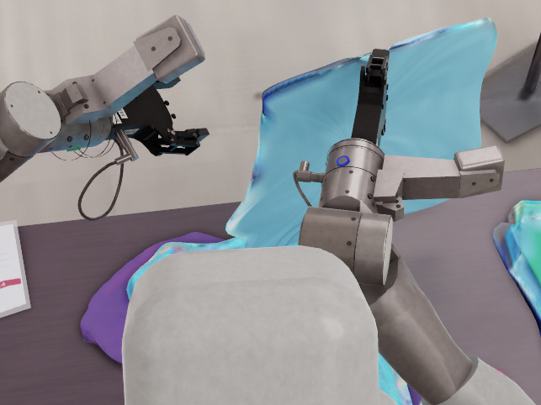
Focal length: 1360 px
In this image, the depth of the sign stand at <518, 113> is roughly 2.72 m.
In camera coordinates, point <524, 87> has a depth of 2.75 m.
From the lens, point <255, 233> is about 1.65 m away.
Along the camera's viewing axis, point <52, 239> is 1.80 m out.
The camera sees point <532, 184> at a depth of 1.88 m.
